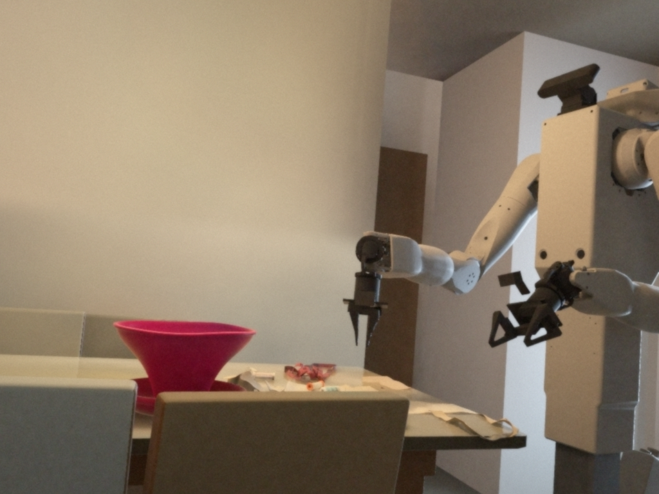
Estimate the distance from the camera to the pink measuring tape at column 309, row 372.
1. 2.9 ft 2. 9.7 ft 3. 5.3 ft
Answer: 3. 5.3 ft
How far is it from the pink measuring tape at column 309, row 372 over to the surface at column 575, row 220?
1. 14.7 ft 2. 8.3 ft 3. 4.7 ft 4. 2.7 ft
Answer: 4. 2.7 ft
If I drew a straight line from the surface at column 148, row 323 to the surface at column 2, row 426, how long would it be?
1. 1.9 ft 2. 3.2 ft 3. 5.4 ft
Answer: 1. 1.9 ft
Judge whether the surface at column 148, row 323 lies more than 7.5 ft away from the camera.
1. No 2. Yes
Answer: 1. No
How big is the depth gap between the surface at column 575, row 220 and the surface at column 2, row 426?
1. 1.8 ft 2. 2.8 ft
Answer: 2. 2.8 ft
